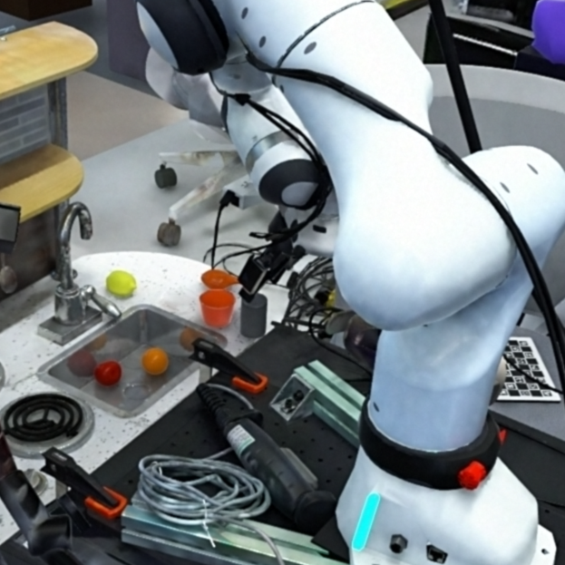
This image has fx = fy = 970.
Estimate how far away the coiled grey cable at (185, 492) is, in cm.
97.7
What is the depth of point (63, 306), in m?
1.49
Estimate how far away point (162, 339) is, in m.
1.61
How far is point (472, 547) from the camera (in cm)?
89.0
